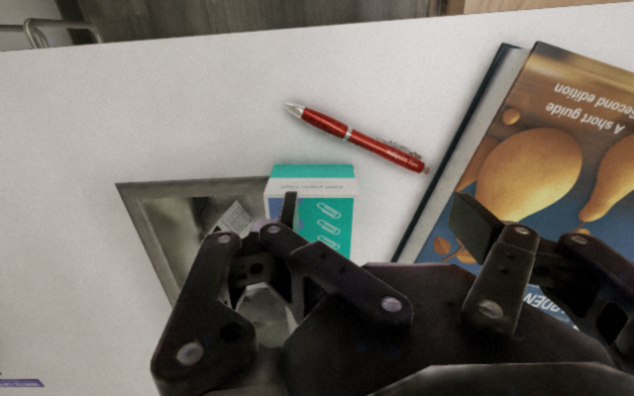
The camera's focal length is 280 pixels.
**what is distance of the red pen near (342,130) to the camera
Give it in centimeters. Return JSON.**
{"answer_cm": 23.1}

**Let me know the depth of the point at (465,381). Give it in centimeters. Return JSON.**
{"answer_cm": 3.9}

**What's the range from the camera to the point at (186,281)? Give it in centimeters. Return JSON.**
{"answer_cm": 8.7}

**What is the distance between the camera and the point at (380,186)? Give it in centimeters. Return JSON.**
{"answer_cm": 27.0}

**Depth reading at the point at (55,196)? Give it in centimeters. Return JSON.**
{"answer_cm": 28.6}

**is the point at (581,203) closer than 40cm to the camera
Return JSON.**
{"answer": true}

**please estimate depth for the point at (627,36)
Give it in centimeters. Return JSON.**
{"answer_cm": 20.4}

